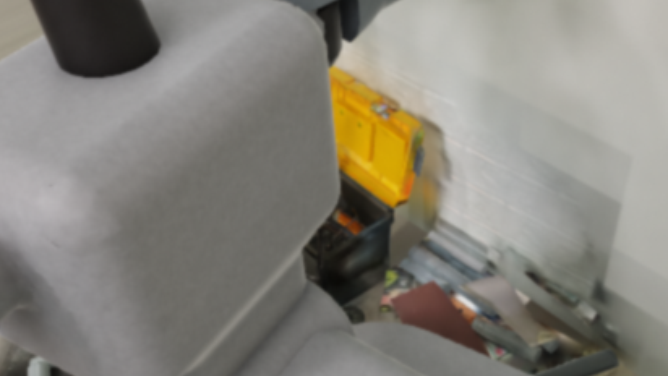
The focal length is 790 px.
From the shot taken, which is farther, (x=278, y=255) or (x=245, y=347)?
(x=245, y=347)

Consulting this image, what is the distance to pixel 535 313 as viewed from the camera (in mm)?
1390

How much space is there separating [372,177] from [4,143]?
0.990 m

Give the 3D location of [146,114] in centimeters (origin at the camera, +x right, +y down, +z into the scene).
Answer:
(-12.3, -4.8, 54.1)

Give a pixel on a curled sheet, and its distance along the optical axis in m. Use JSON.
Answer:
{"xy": [537, 334], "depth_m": 1.317}

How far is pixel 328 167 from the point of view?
0.711 m

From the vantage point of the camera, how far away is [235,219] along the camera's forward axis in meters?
0.613

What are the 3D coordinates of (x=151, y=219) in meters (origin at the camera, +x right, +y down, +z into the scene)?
(-0.118, 0.021, 0.530)

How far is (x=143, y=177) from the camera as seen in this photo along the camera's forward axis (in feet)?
1.711

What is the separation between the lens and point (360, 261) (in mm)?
1408

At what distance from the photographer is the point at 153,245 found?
1.771 feet

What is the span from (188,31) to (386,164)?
32.38 inches

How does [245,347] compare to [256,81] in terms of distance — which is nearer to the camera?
[256,81]

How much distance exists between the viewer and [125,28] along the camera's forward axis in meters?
0.568

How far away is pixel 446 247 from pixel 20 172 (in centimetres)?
108.9

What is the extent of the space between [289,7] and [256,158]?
12.8cm

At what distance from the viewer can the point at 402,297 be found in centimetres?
141.4

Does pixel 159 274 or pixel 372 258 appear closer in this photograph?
pixel 159 274
